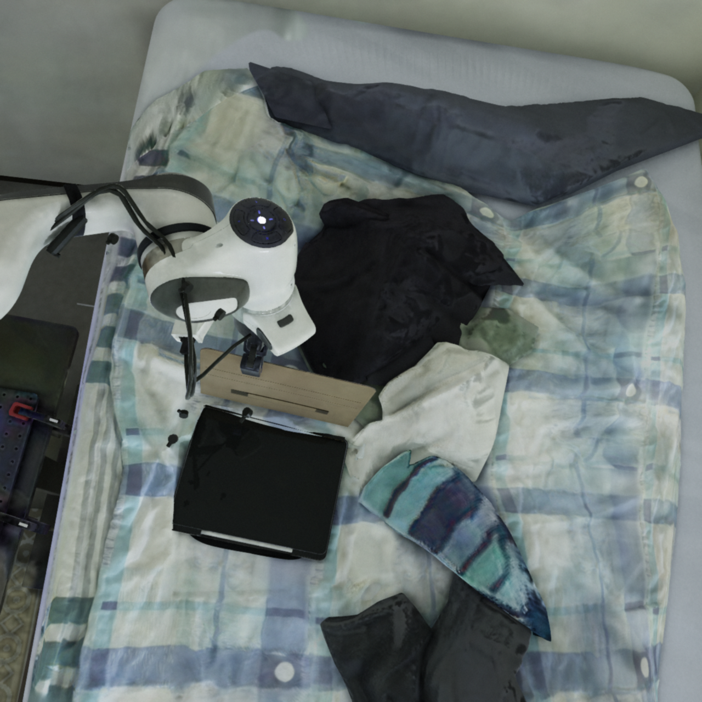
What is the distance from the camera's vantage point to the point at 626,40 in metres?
1.573

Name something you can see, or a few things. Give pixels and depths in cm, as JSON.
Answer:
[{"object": "teal striped cloth", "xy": [423, 499], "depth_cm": 115.5}, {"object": "dark blue grey clothing", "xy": [545, 134], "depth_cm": 138.3}, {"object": "black tablet", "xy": [271, 503], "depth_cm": 113.7}, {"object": "white cloth", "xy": [440, 417], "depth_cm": 116.5}]

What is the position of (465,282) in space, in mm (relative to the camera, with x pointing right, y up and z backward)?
(232, 140, -1287)

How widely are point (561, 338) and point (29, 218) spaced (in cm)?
100.2

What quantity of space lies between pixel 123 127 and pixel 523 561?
1.675m

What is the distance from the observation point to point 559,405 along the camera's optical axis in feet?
4.102

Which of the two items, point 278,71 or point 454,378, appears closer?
point 454,378

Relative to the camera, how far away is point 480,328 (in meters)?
1.283

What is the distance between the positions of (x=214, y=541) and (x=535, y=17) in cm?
137.5

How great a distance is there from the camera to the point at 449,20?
1527mm

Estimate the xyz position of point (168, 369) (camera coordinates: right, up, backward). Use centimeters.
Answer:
(-33.4, -3.5, -115.9)

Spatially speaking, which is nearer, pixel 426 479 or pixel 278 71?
pixel 426 479

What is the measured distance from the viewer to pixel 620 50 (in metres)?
1.604

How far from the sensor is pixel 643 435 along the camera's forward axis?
1.219m

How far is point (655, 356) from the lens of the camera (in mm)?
1279

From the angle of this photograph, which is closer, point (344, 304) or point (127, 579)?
point (127, 579)

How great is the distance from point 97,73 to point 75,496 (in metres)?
1.214

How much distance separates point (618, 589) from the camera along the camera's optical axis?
44.04 inches
